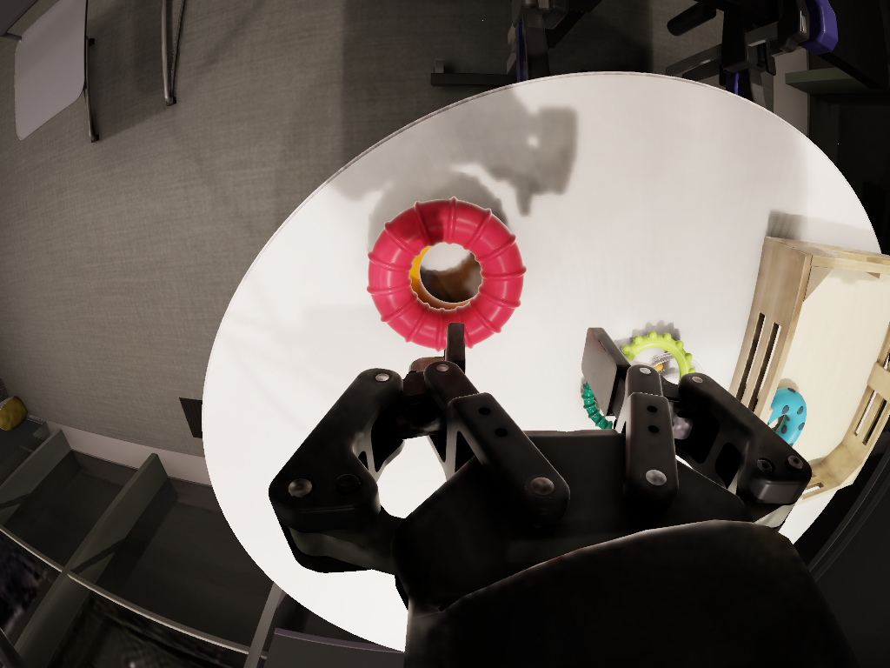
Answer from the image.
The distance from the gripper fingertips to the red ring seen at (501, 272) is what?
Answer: 6.4 cm
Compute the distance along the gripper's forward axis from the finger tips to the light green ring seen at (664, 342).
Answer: 9.7 cm
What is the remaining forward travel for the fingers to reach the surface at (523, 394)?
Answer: 11.3 cm
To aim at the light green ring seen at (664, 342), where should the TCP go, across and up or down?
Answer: 13.0 cm right / 4.9 cm down
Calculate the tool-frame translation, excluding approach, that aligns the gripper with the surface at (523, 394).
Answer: 2.5 cm right / 10.5 cm down
